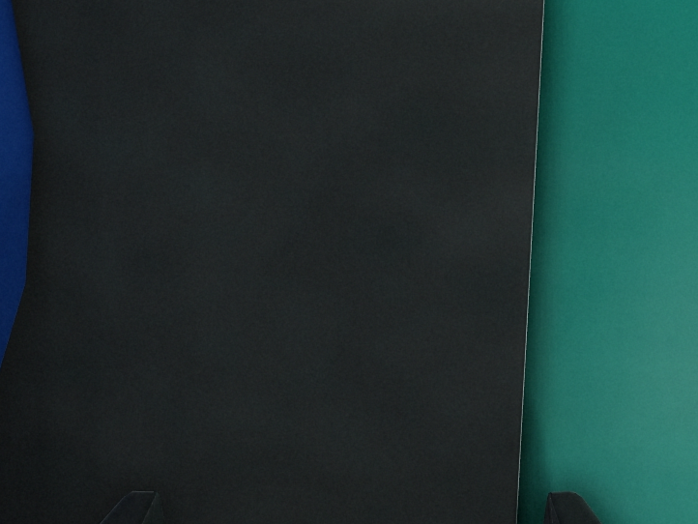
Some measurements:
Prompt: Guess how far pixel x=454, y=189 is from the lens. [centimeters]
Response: 10.5

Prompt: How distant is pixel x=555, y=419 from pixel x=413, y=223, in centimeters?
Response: 2.7

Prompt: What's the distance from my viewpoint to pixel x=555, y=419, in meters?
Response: 0.107

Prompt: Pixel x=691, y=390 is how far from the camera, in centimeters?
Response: 10.3

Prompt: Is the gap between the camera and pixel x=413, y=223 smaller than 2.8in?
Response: no

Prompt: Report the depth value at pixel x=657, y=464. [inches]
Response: 4.1

